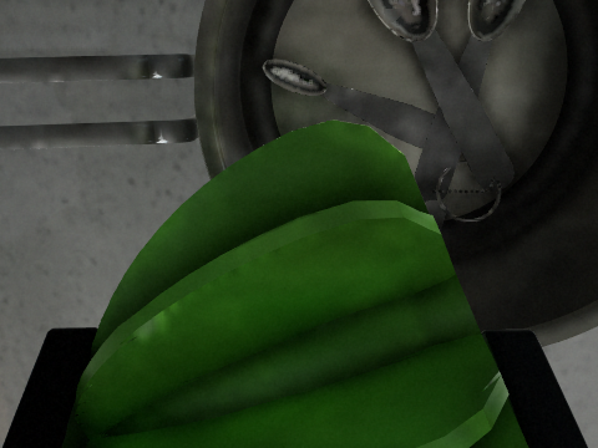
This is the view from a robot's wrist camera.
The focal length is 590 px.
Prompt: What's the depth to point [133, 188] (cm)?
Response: 29 cm

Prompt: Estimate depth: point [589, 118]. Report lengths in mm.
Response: 270 mm

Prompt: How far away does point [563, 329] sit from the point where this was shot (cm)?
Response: 20 cm

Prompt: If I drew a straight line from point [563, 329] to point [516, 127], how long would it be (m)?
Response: 0.11 m

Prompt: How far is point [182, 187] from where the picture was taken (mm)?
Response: 291 mm

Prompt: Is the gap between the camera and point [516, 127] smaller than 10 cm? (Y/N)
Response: N

